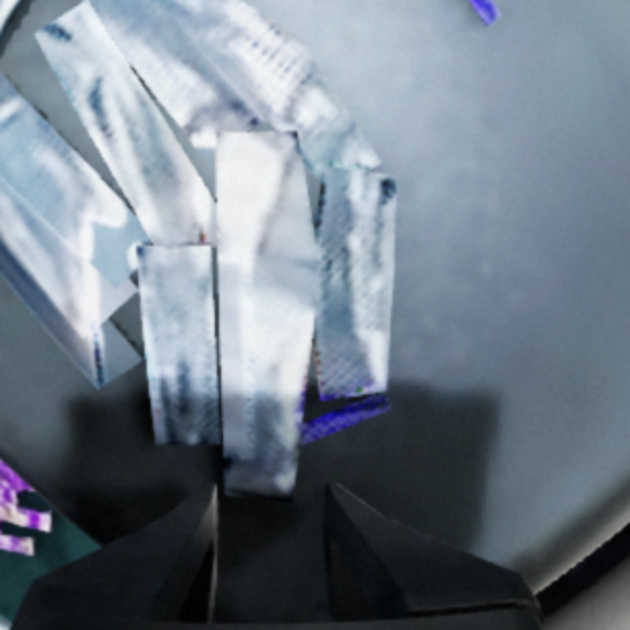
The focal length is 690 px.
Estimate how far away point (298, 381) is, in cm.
15.1
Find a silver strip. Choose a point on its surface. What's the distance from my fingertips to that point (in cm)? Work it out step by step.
Where the fingertips would meet: pixel (270, 505), depth ~ 15.9 cm
Silver strip: pixel (261, 168), depth ~ 13.7 cm
Ahead = object depth - fingertip depth = 13.7 - 15.9 = -2.2 cm
Right of the fingertips ~ -0.2 cm
Down from the fingertips ~ -7.7 cm
Straight-line distance = sqrt(ahead**2 + right**2 + down**2) = sqrt((-2.2)**2 + (-0.2)**2 + (-7.7)**2) = 8.0 cm
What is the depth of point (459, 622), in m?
0.08
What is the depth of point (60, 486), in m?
0.17
